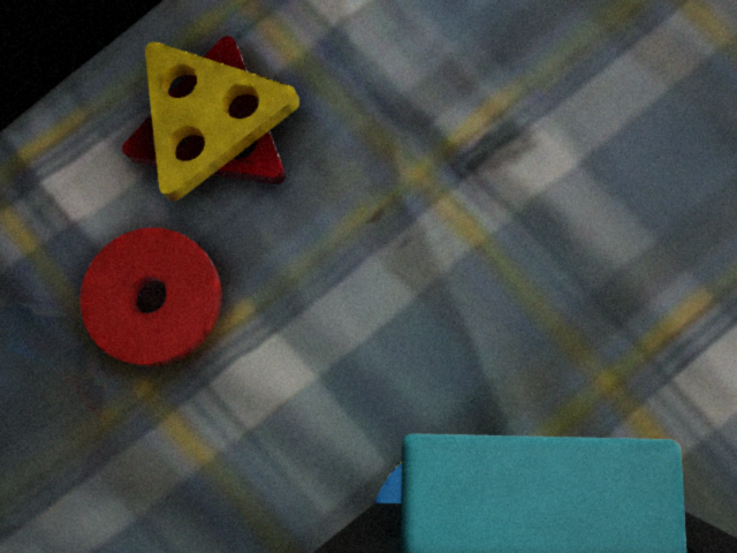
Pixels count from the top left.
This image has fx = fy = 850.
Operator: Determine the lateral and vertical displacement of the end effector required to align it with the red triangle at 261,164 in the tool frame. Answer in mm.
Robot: 65 to the left, then 34 up
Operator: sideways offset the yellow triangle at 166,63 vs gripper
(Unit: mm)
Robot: 96 to the left
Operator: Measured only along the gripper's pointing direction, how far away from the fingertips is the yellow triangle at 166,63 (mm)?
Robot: 181
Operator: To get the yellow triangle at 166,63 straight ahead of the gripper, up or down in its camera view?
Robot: up
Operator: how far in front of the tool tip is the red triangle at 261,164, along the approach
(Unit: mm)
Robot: 175
